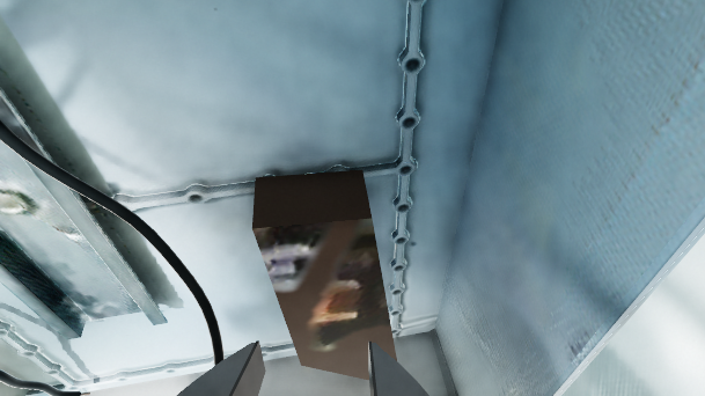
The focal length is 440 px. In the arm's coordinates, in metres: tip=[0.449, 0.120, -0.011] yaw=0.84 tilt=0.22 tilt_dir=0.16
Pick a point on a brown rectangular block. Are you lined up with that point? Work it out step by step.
Brown rectangular block: at (340, 257)
Going straight down, the gripper lands at: (307, 257)
Offset right in the picture ≈ 0.010 m
Offset up in the picture ≈ -0.002 m
Picture right, in the arm's axes = (cos(yaw), sin(yaw)) = (cos(0.84), sin(0.84)) = (0.667, 0.745)
Picture up, in the arm's axes = (-sin(yaw), cos(yaw)) = (-0.745, 0.667)
Move = offset right × picture right + offset up × picture up = 0.010 × (0.667, 0.745) + (-0.002) × (-0.745, 0.667) = (0.008, 0.006) m
Goal = tip + move = (0.449, 0.120) + (0.008, 0.006) = (0.457, 0.126) m
Distance to move = √(0.008² + 0.006²) = 0.010 m
Lined up (within 0.02 m)? 0.010 < 0.02, so yes
